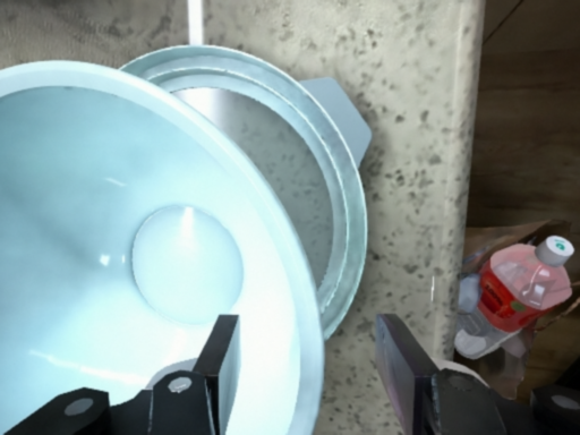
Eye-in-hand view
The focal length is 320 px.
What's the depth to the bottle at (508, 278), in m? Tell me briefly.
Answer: The camera is 0.430 m from the bottle at (508, 278).
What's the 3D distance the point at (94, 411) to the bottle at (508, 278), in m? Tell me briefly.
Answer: Roughly 0.495 m.
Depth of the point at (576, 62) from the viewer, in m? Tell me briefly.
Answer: It's about 0.820 m away.
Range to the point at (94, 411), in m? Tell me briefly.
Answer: 0.064 m.
